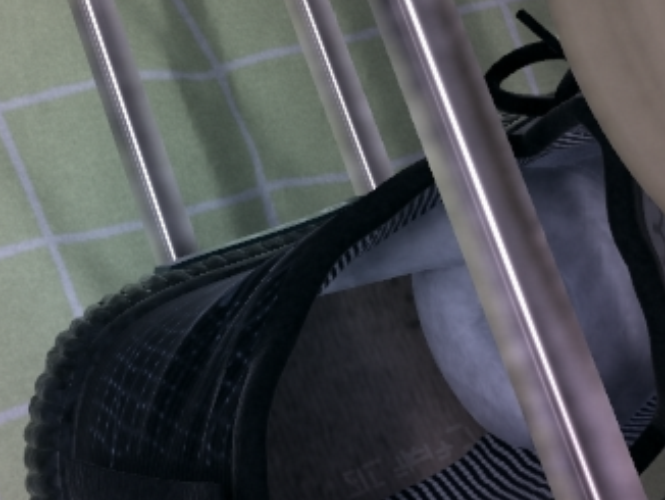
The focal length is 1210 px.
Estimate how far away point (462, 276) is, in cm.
27.1
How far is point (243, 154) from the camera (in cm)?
38.9
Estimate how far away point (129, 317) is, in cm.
27.2
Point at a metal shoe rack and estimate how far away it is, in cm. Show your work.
Position in the image: (576, 425)
Edges: (459, 244), (536, 214)
Size in the image = √((536 − 459)² + (244 − 214)²) = 83 px
True size ≈ 1.2 cm
Distance from the camera = focal length × true size / size in the image = 1210 × 1.2 / 83 = 17.5 cm
